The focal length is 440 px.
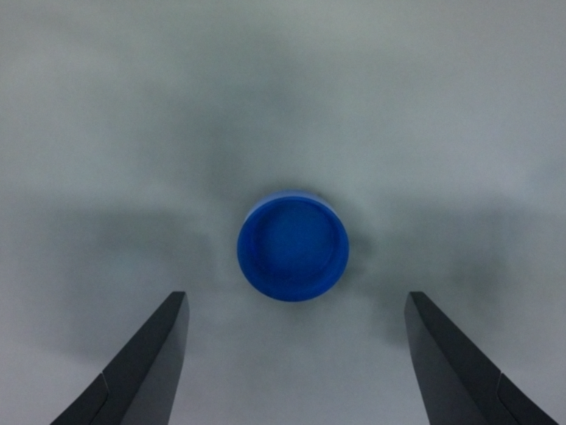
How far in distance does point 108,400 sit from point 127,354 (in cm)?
1.4

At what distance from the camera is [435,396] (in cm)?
11.3

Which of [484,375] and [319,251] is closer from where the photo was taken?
[484,375]

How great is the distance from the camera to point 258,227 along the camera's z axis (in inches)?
6.43

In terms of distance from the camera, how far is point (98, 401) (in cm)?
9.3

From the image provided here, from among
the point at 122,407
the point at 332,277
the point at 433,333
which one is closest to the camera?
the point at 122,407

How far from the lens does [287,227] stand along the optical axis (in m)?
0.163

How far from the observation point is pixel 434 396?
0.114 meters

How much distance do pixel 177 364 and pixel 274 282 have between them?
5.5cm

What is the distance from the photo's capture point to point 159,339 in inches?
4.36

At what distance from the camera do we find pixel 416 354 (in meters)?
0.124

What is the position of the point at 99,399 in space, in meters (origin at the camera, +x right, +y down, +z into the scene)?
(-0.040, 0.040, 0.094)

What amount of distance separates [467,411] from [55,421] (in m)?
0.088

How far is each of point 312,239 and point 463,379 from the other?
77 millimetres

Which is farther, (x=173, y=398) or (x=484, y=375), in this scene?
(x=173, y=398)

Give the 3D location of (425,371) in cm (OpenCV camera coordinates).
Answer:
(3.9, 4.3, 11.9)

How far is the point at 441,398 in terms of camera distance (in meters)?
0.110
